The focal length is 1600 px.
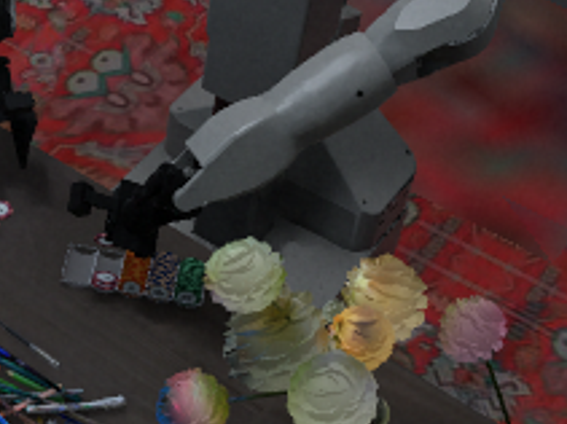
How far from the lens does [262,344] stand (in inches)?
75.64

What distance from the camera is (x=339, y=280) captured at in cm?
309.8

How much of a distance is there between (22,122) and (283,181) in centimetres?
86.5

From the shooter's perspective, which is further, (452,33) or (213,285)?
(452,33)

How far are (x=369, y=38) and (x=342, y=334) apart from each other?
0.434m

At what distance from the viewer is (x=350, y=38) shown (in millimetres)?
2131

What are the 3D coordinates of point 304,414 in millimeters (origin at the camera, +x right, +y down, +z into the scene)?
(25, 236, 1859)

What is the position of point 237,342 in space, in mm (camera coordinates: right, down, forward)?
(-55, 159, 1949)

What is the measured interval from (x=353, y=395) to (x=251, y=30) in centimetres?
102.5

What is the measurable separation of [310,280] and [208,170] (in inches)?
40.30

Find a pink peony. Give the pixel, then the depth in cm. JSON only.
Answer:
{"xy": [466, 331], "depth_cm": 196.8}

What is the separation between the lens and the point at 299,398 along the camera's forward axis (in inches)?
72.94

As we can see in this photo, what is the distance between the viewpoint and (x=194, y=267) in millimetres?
2335

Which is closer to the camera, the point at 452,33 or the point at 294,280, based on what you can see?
the point at 452,33

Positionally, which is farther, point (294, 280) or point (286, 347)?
point (294, 280)

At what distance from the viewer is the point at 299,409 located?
1858 mm

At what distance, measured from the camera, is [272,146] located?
210.8cm

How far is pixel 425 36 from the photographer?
210.7cm
